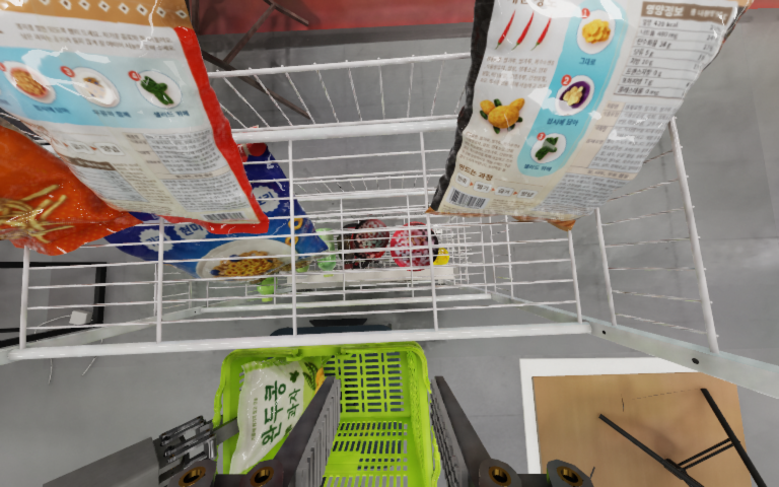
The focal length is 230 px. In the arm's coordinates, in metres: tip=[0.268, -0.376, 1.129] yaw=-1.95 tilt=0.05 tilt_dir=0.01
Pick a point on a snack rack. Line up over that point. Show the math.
Snack rack: at (714, 363)
Going straight down, the gripper lands at: (393, 276)
Error right in the picture ~ 0.224 m
Error up in the picture ~ 0.004 m
Picture right, in the arm's axes = (cos(yaw), sin(yaw)) = (cos(-1.95), sin(-1.95)) = (-0.370, -0.929)
Picture up, in the arm's axes = (-sin(yaw), cos(yaw)) = (0.929, -0.370)
Move = error right * picture right + error up * picture up = 0.224 * (-0.370, -0.929) + 0.004 * (0.929, -0.370) = (-0.079, -0.210) m
Goal = tip + move = (0.268, -0.376) + (-0.079, -0.210) = (0.189, -0.586) m
Distance to move = sqrt((-0.079)**2 + (-0.210)**2) = 0.224 m
Lined up already (within 0.02 m)? 0.224 >= 0.02, so no
